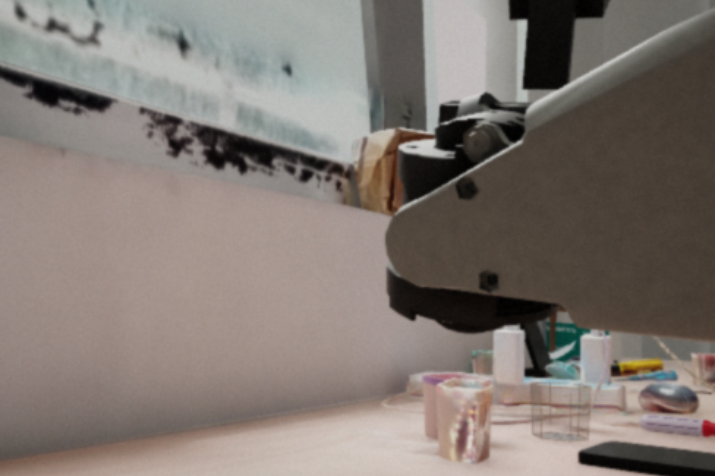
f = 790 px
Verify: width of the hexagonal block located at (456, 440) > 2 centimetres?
Yes.
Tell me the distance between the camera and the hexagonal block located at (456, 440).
53.5 centimetres.
